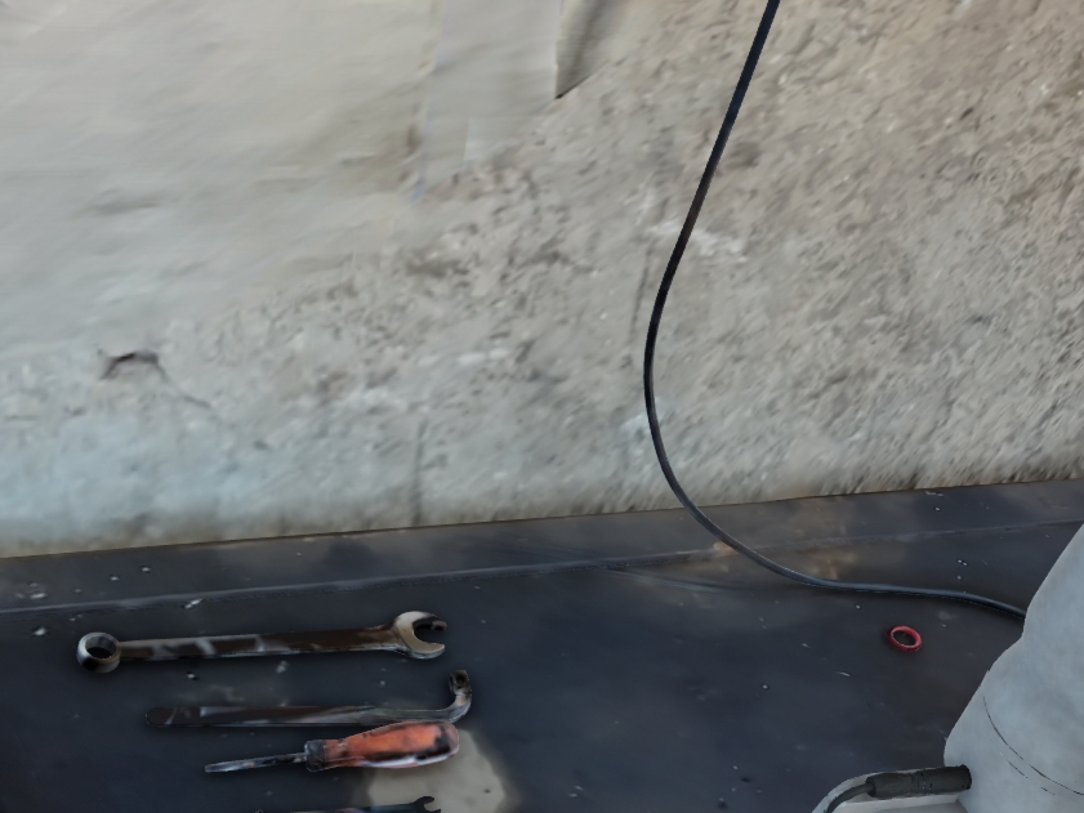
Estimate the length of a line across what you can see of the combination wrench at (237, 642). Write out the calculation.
Actual span ~ 24.7 cm
Edge pixels: (77, 649), (414, 635)
Span in pixels = sqrt((414 - 77)**2 + (649 - 635)**2) = 337 px
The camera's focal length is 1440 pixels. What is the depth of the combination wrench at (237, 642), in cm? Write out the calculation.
Distance = focal length * actual span / span in pixels = 1440 * 24.7 / 337 = 105.5 cm
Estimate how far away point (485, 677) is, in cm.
105.8
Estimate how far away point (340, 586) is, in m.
1.102
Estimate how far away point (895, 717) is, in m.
1.070
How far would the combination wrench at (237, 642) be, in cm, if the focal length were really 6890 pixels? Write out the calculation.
Distance = focal length * actual span / span in pixels = 6890 * 24.7 / 337 = 505.0 cm
